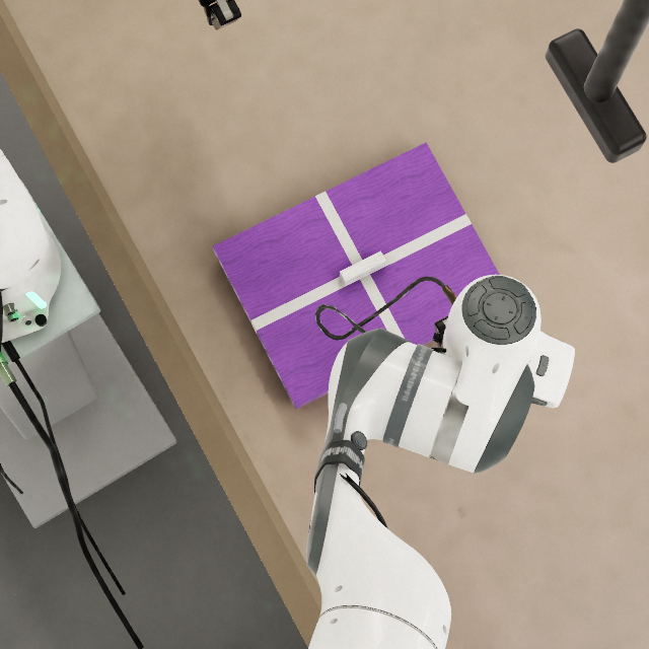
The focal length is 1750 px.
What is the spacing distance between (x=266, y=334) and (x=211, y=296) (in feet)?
0.335

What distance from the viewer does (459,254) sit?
213.9cm

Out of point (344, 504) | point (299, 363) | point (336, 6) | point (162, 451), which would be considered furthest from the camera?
point (162, 451)

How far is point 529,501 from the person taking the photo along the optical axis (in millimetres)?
2116

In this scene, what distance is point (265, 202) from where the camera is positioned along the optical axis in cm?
220.0

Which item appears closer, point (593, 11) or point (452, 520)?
point (452, 520)

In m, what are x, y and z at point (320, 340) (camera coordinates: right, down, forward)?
(-0.004, 0.019, 2.112)

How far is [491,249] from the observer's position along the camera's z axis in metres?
2.189

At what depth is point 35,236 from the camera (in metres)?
1.901

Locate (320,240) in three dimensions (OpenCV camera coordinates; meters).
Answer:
(-0.004, -0.102, 2.141)

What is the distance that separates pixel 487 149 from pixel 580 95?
950 millimetres

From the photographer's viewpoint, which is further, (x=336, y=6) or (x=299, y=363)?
(x=336, y=6)

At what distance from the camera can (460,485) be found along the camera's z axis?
212.0 cm

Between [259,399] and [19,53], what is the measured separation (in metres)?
0.550

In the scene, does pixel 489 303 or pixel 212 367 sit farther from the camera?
pixel 212 367

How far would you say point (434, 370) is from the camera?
161.2 cm

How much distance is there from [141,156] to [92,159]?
0.202 ft

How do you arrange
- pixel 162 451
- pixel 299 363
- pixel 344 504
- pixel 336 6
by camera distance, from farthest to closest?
pixel 162 451, pixel 336 6, pixel 299 363, pixel 344 504

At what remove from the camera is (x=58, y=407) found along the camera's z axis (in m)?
2.769

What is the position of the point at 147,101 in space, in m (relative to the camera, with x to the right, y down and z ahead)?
(-0.226, -0.284, 2.230)

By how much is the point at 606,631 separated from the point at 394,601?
2.301 ft

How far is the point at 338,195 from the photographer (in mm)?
2155

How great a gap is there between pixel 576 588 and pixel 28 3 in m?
1.014
